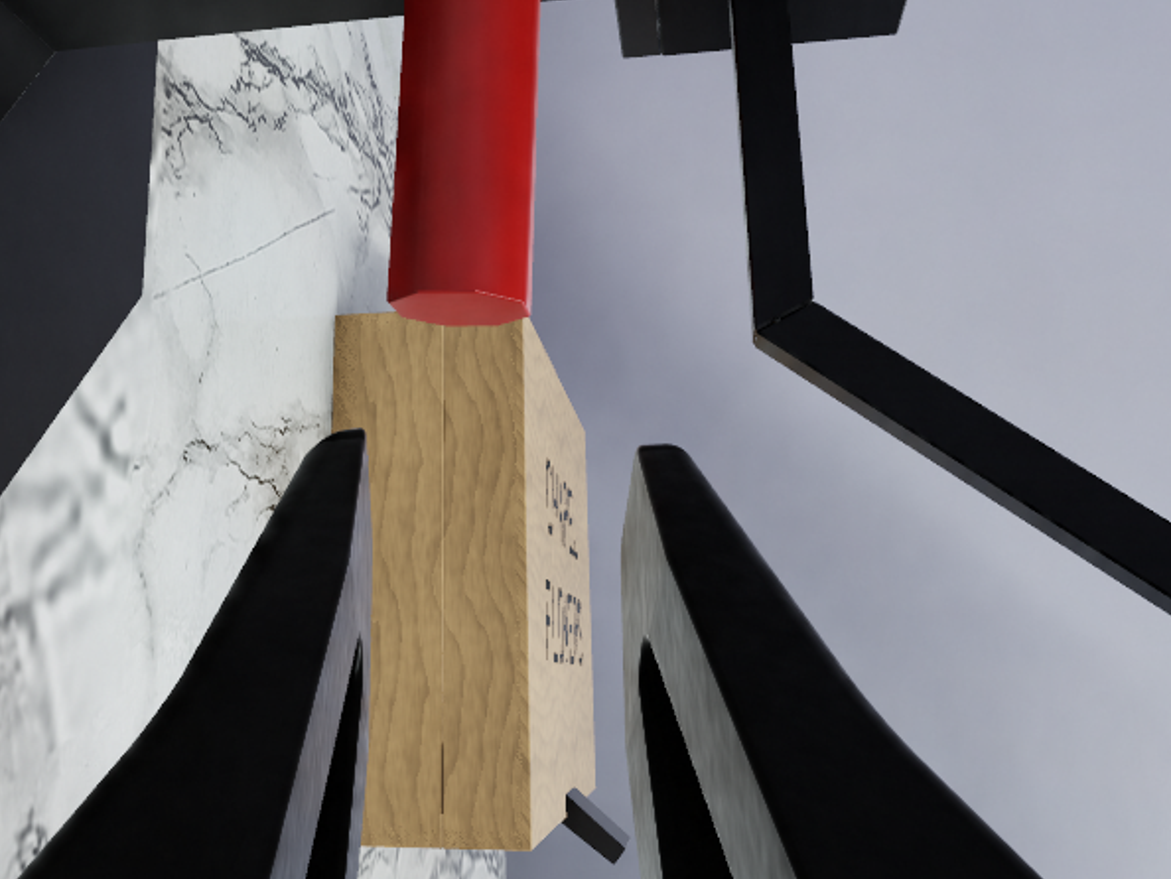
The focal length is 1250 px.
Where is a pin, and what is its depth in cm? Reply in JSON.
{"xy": [474, 111], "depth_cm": 13.5}
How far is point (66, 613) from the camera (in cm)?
21.2
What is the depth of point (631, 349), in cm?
77.4
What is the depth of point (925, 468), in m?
0.722
